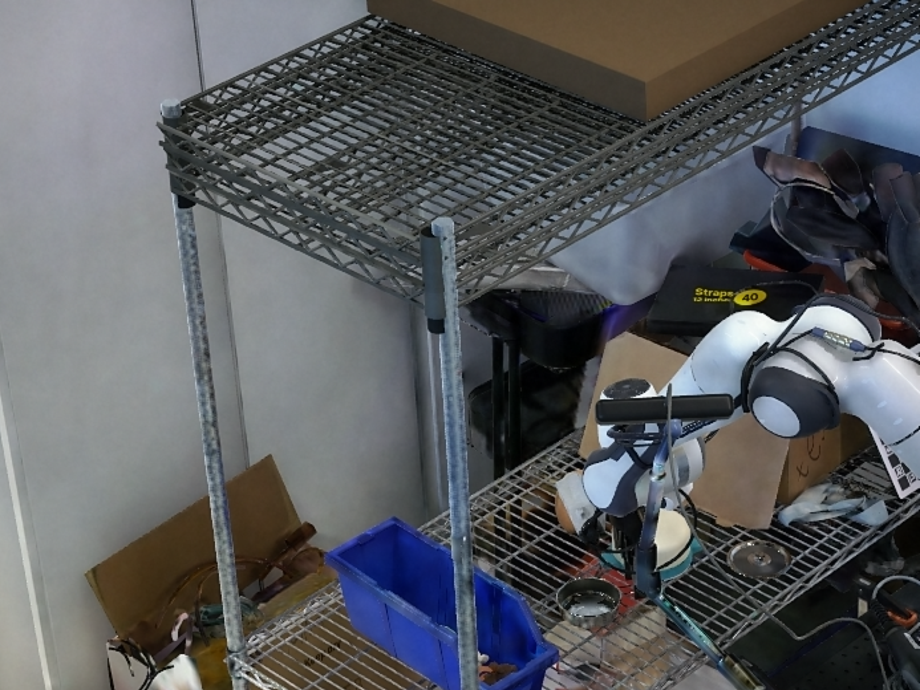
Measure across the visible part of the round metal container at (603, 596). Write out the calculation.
Physical size ≈ 9.3 cm
Opposite edges: (557, 603), (619, 603)
Apparent size = 619 - 557 = 62 px
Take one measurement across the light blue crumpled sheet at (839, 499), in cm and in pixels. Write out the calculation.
Physical size ≈ 14.9 cm
Opposite edges: (795, 499), (889, 499)
Apparent size = 889 - 795 = 94 px
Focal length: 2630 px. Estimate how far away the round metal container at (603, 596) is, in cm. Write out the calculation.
Depth = focal length * physical size / apparent size = 2630 * 9.3 / 62 = 394.5 cm
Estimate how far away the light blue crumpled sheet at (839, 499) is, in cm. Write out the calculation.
Depth = focal length * physical size / apparent size = 2630 * 14.9 / 94 = 416.9 cm
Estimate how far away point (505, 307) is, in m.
4.68
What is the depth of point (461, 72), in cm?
351.4
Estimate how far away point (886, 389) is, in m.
3.29
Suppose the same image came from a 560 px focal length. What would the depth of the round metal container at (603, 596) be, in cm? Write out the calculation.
Depth = focal length * physical size / apparent size = 560 * 9.3 / 62 = 84.0 cm
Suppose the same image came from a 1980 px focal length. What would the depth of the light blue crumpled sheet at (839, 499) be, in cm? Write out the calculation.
Depth = focal length * physical size / apparent size = 1980 * 14.9 / 94 = 313.9 cm
